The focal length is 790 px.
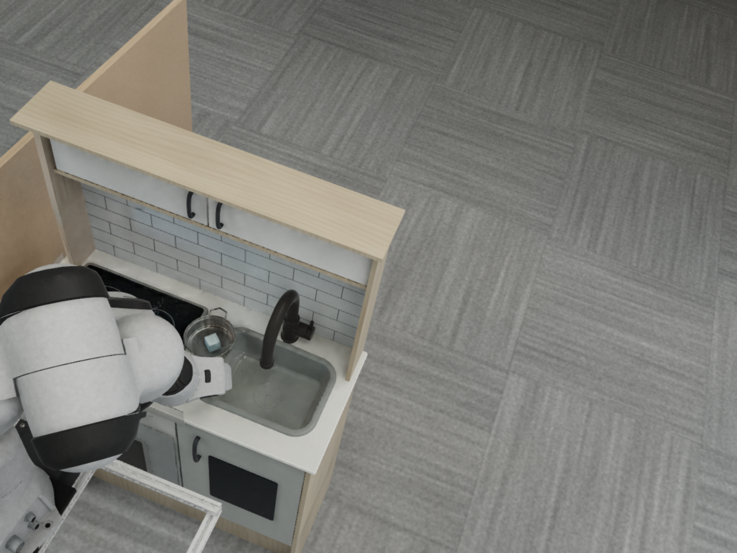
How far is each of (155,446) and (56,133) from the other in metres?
0.679

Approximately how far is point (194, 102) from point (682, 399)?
78.68 inches

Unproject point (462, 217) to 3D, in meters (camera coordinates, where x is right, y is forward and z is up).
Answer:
(0.332, 2.821, 0.209)

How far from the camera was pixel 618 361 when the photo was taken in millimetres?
2533

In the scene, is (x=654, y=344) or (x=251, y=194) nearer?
(x=251, y=194)

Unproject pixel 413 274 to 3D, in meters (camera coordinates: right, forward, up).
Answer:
(0.150, 2.632, 0.007)

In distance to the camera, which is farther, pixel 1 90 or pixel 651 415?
pixel 1 90

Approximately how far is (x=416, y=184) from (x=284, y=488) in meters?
1.562

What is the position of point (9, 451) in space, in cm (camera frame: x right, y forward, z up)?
(-51.5, 114.1, -25.1)

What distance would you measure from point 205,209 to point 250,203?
0.140 meters

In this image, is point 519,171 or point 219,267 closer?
point 219,267

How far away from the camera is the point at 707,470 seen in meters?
2.338

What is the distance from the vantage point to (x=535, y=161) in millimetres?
3054

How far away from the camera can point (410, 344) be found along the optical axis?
246.2 cm

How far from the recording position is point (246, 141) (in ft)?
9.516

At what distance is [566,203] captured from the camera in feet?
9.639

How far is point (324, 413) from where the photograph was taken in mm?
1517

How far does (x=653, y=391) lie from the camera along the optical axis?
2.482 metres

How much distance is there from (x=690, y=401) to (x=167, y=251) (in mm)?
1722

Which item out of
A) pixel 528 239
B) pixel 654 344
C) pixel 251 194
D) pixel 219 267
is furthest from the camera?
pixel 528 239

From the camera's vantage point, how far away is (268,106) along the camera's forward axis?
3.032m

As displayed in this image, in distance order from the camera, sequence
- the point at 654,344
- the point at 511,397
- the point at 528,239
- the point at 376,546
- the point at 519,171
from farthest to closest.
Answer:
the point at 519,171
the point at 528,239
the point at 654,344
the point at 511,397
the point at 376,546

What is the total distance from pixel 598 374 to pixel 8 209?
175.6cm
